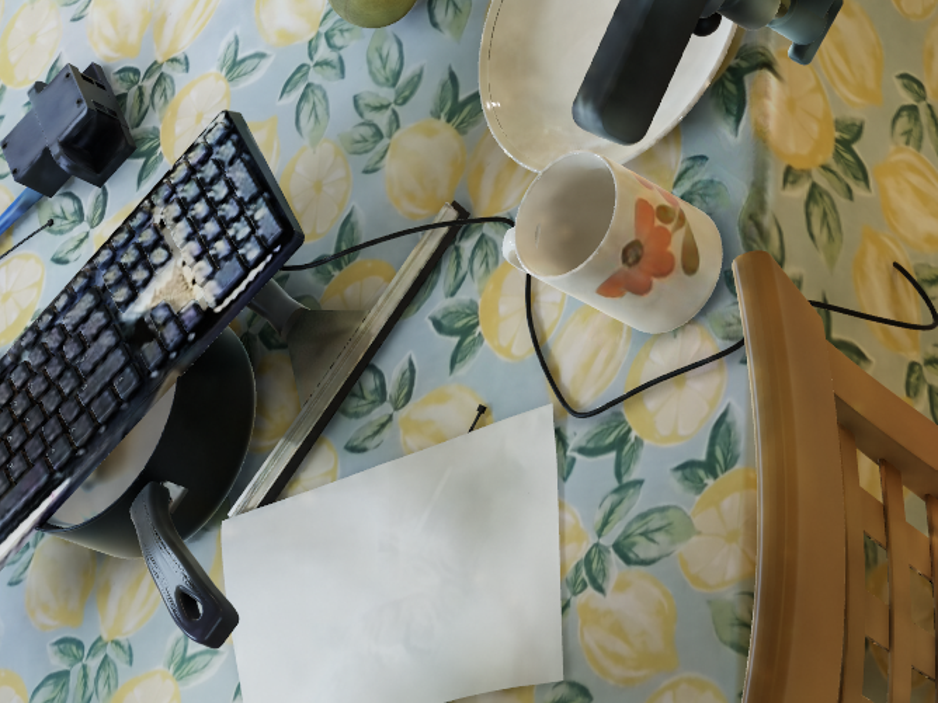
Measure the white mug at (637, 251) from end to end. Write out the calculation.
True span: about 12.7 cm
Endpoints: (525, 193), (713, 291)
Span in the image = sqrt((713 - 525)^2 + (291 - 193)^2) = 212 px
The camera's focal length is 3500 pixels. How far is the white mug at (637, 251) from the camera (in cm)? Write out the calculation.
Depth = focal length * true span / span in the image = 3500 * 12.7 / 212 = 209.7 cm
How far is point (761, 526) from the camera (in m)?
1.76
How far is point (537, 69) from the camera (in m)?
2.27
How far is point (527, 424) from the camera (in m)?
2.18
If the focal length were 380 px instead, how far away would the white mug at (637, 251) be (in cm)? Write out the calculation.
Depth = focal length * true span / span in the image = 380 * 12.7 / 212 = 22.8 cm
